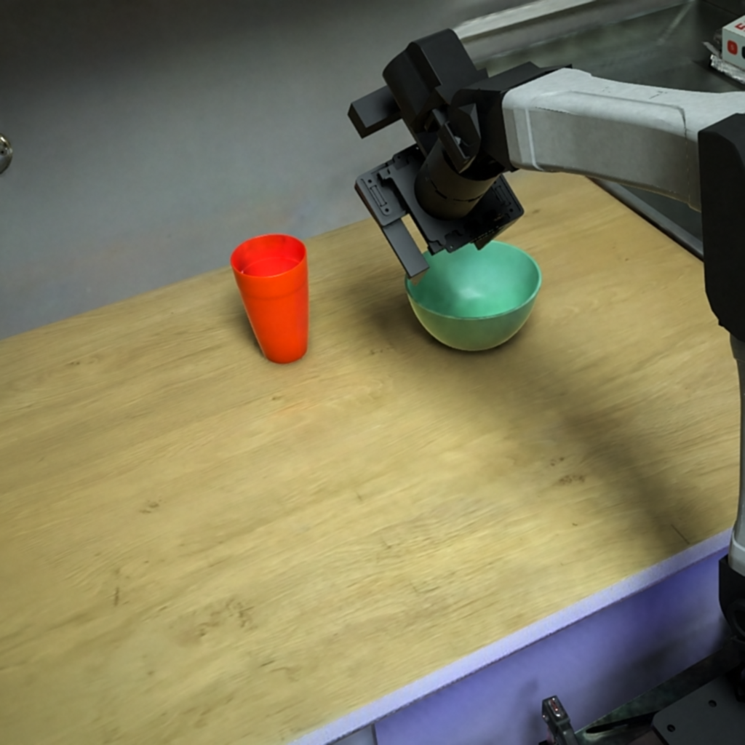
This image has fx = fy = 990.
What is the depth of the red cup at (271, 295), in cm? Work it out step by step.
Physical size ~ 14.3 cm
Edges: (266, 235), (278, 363)
Apparent size = sqrt((278 - 266)**2 + (363 - 235)**2) = 129 px
Depth = focal length * physical size / apparent size = 990 * 14.3 / 129 = 109.7 cm
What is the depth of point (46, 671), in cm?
83.4
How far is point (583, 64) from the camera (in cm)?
164.1
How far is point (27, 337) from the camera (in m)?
1.190
